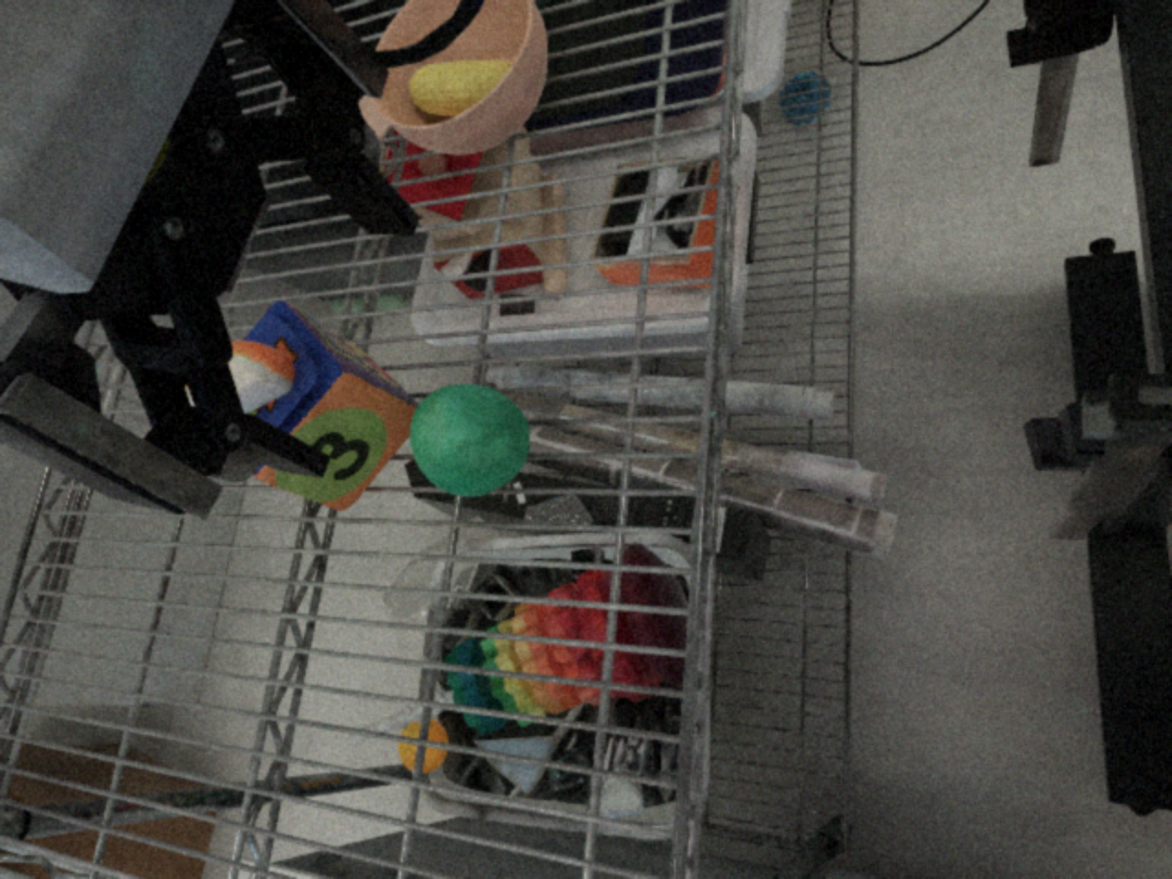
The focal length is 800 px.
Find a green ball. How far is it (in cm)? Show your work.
Position in the image: (477, 442)
Edges: (410, 440), (529, 440)
Size in pixels = 529 - 410 = 119 px
Real size: about 6.4 cm
Distance = focal length * real size / size in pixels = 800 * 6.4 / 119 = 43.0 cm
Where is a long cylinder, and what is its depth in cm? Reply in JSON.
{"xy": [784, 460], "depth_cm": 94.8}
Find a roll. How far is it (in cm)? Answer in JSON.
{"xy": [784, 405], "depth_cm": 96.4}
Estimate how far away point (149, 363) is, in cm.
21.5
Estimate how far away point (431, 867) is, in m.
0.842
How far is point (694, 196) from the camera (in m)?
0.891
